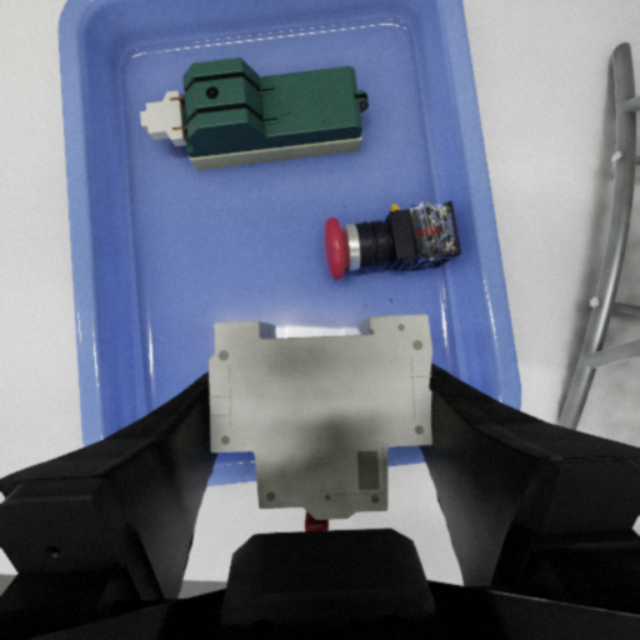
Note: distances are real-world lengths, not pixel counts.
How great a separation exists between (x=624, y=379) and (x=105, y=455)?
0.296 metres

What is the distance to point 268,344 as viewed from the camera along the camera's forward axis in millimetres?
102

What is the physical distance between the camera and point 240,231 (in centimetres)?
22.4

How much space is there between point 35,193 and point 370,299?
0.842 ft

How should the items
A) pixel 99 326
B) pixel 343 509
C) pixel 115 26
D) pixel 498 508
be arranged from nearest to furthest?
pixel 498 508 → pixel 343 509 → pixel 99 326 → pixel 115 26

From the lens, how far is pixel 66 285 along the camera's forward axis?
226mm

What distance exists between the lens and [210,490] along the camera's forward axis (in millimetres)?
216

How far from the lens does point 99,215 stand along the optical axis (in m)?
0.200

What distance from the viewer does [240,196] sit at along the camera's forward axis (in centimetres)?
22.5

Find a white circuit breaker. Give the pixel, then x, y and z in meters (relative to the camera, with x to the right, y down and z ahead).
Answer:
[311,426], at (-0.003, 0.034, 0.101)

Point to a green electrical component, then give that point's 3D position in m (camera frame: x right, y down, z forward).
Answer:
(210, 116), at (-0.064, -0.119, 0.185)

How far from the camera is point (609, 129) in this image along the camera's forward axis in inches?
8.99

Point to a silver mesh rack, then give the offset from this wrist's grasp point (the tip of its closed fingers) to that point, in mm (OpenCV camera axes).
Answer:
[578,388], offset (165, 18, 75)

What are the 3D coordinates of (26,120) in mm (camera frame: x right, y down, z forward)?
(-219, -149, 235)

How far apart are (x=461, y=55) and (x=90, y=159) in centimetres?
24.2

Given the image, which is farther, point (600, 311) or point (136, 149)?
point (136, 149)

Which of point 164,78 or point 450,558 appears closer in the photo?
point 450,558

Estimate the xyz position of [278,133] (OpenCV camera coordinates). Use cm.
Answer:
(-2.7, -11.9, 20.0)

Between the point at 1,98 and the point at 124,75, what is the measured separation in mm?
96

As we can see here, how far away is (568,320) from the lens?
22.0 centimetres
